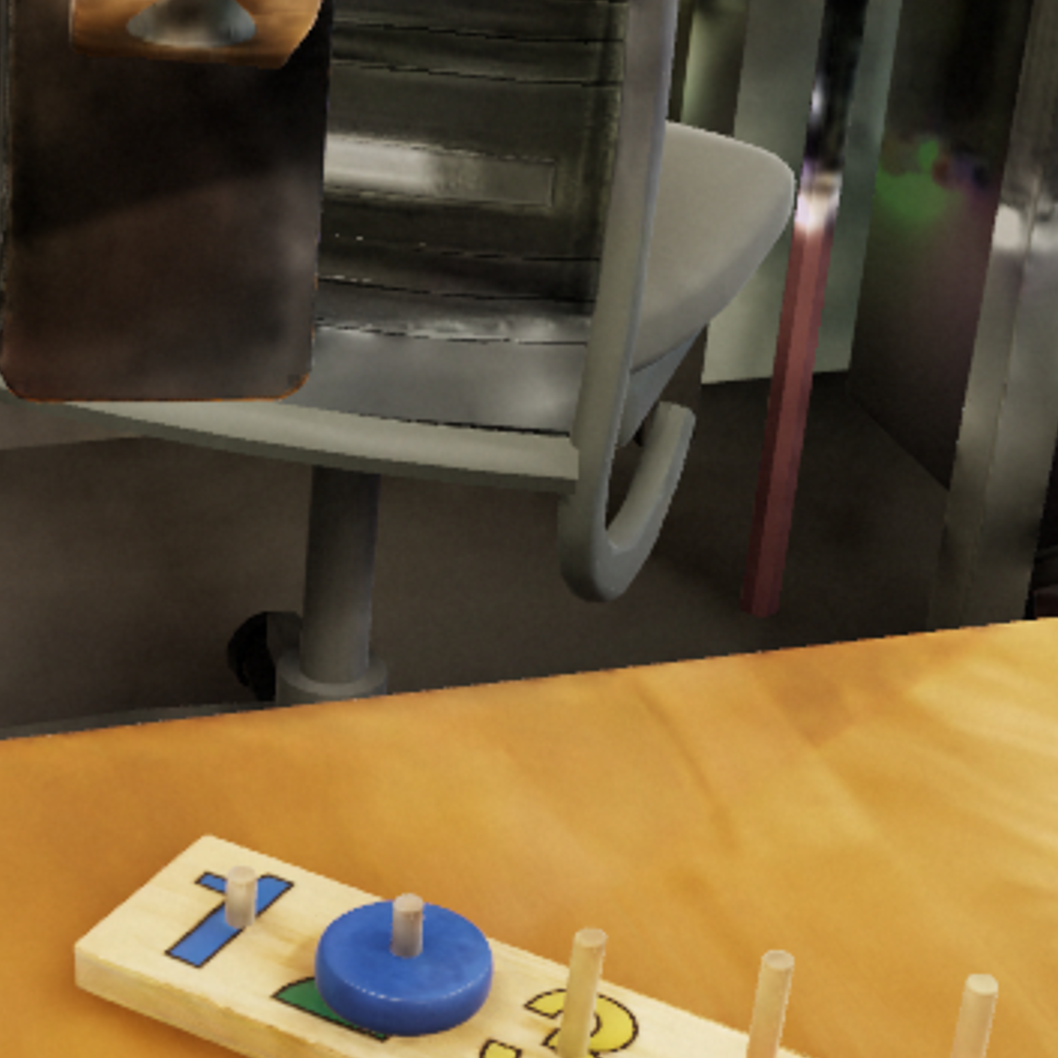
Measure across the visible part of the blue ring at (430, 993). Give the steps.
Real size ≈ 3.8 cm
Edge pixels: (314, 968), (493, 968)
Apparent size = 493 − 314 = 179 px
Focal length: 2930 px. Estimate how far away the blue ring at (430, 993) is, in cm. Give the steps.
Distance from the camera = focal length × real size / apparent size = 2930 × 3.8 / 179 = 62.2 cm
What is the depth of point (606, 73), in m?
1.53
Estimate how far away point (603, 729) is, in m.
0.76
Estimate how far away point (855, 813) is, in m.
0.73
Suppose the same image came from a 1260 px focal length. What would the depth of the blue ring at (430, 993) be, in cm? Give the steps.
Distance from the camera = focal length × real size / apparent size = 1260 × 3.8 / 179 = 26.7 cm
